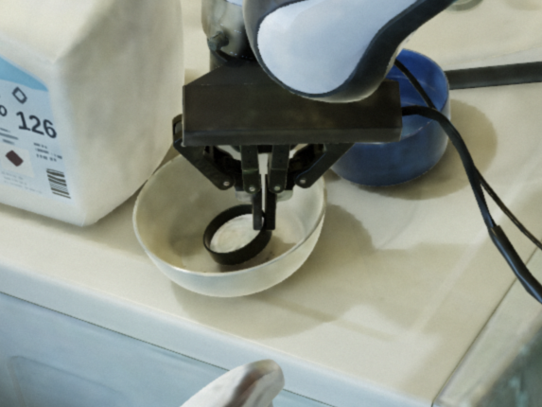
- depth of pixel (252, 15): 1.61m.
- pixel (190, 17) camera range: 2.14m.
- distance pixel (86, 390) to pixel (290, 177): 0.28m.
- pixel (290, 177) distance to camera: 1.86m.
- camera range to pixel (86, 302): 1.94m.
